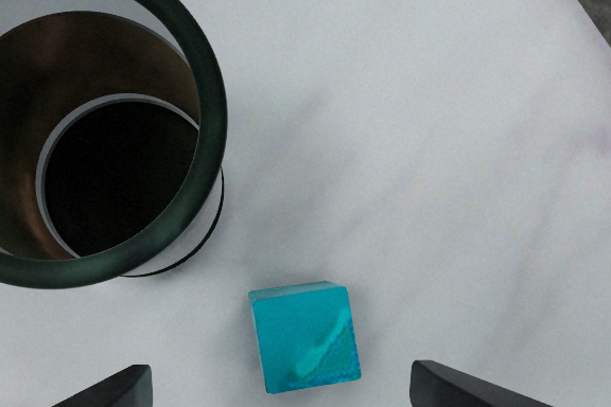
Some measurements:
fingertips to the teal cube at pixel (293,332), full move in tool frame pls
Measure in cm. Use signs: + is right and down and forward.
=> 1.0, 1.5, 6.9
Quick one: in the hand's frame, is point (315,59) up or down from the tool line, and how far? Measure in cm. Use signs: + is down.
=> -9.7
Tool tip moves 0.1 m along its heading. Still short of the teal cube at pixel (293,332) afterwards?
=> No
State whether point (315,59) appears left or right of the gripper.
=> right
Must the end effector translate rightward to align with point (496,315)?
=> Yes
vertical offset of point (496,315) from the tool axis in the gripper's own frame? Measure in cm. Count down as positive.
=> 2.4
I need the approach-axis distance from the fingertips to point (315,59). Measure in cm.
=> 14.2
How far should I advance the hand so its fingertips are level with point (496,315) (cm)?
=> 11.0
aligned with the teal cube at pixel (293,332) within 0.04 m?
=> Yes
